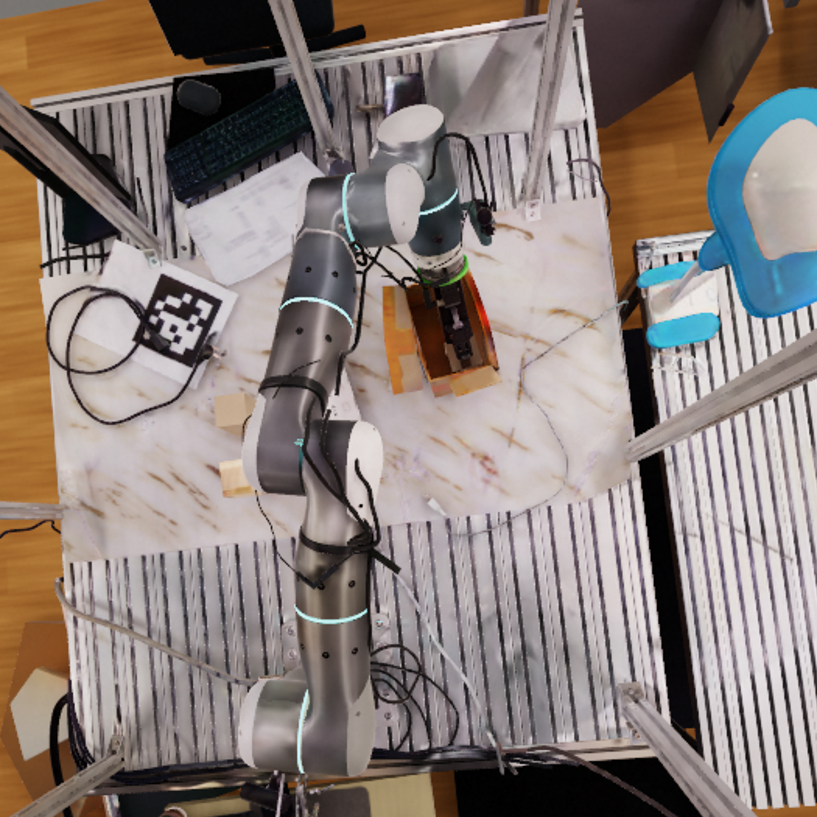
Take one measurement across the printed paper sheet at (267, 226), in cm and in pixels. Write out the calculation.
Actual size ≈ 18.8 cm
Edges: (244, 180), (283, 256)
Apparent size = √((283 - 244)² + (256 - 180)²) = 85 px
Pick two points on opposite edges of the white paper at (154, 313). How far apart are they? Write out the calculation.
Actual size ≈ 22.0 cm
Edges: (133, 360), (176, 266)
Apparent size = √((176 - 133)² + (360 - 266)²) = 103 px
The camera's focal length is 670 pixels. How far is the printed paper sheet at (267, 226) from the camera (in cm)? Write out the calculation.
Distance from the camera = focal length × actual size / apparent size = 670 × 18.8 / 85 = 148.2 cm
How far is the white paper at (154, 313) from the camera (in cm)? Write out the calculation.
Distance from the camera = focal length × actual size / apparent size = 670 × 22.0 / 103 = 143.1 cm
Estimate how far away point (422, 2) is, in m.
2.183
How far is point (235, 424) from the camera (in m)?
1.264
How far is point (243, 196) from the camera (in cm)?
141.1
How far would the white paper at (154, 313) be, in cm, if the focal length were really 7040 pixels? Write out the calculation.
Distance from the camera = focal length × actual size / apparent size = 7040 × 22.0 / 103 = 1503.7 cm
